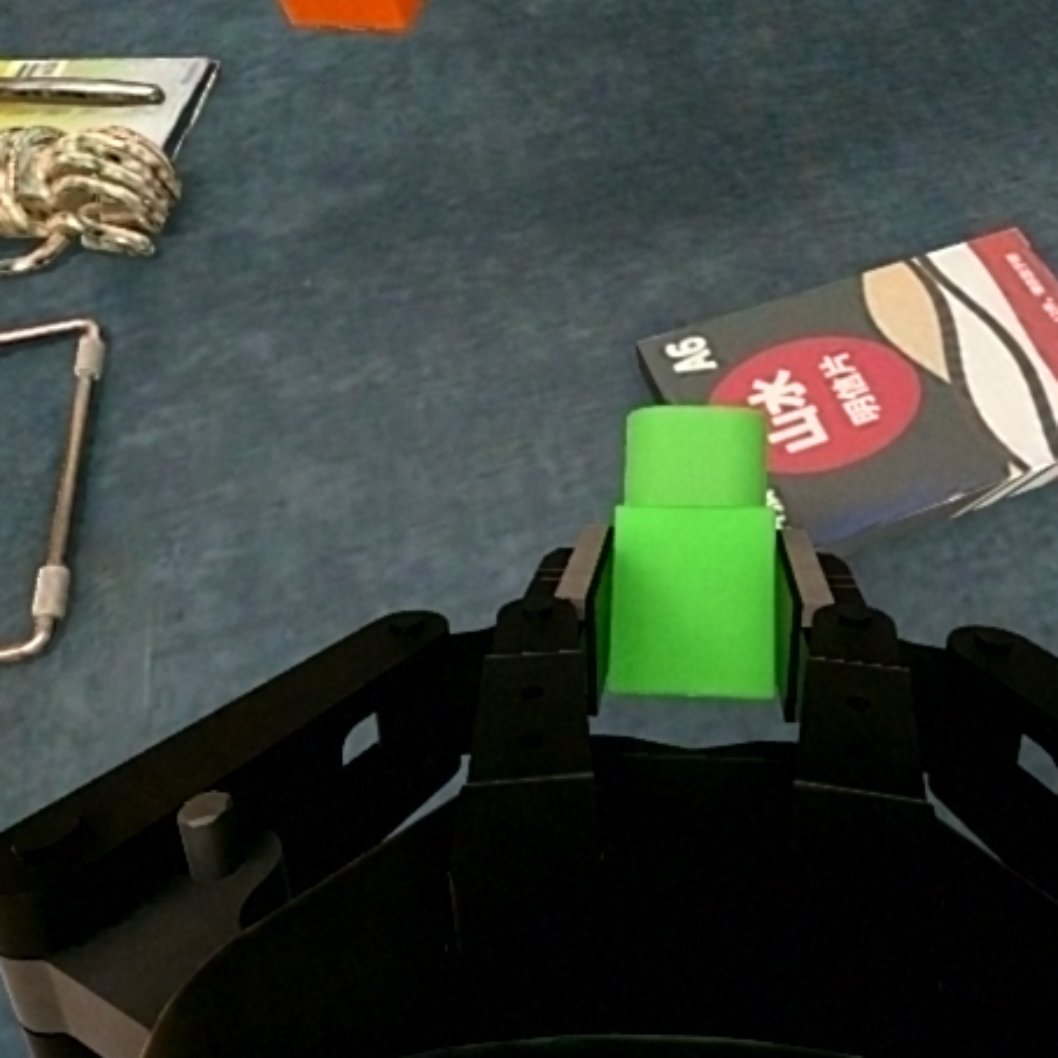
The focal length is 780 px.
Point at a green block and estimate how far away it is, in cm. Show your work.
Pixel: (707, 513)
Edges: (692, 405), (692, 696)
Size in pixels = 696 − 405 = 291 px
Actual size ≈ 5.6 cm
Distance from the camera = focal length × actual size ÷ size in pixels = 780 × 5.6 ÷ 291 = 15.0 cm
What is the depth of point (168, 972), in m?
0.069
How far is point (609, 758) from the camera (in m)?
0.087
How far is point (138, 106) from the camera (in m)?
0.397
